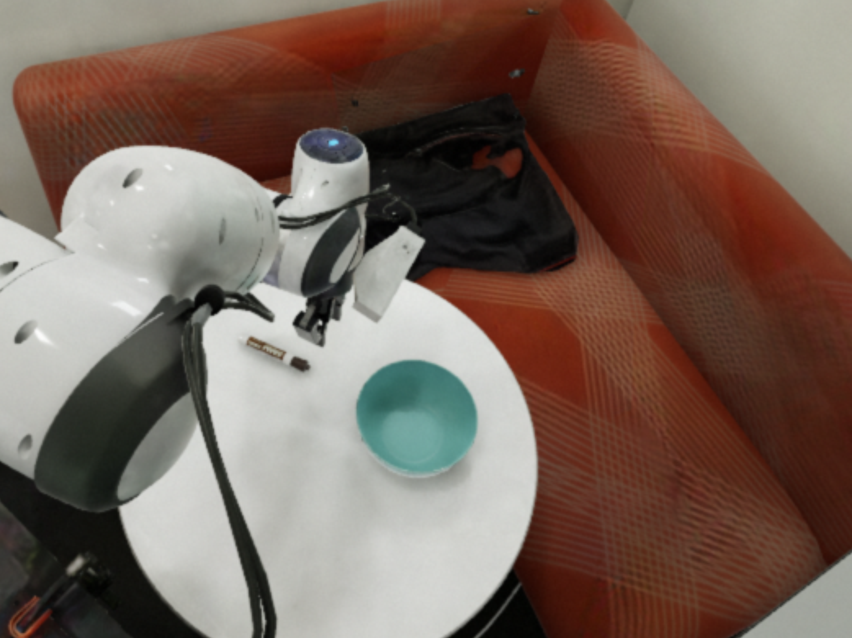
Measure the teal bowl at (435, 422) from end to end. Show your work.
Actual size ≈ 16.9 cm
Opposite edges: (372, 374), (459, 461)
Size in the image = √((459 − 372)² + (461 − 374)²) = 123 px
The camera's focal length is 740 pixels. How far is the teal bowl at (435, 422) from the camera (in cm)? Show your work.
Depth = focal length × actual size / size in the image = 740 × 16.9 / 123 = 101.7 cm
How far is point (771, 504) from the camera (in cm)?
131.0
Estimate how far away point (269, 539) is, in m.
0.982
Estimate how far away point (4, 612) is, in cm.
83.2
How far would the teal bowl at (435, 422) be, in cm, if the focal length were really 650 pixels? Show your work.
Depth = focal length × actual size / size in the image = 650 × 16.9 / 123 = 89.3 cm
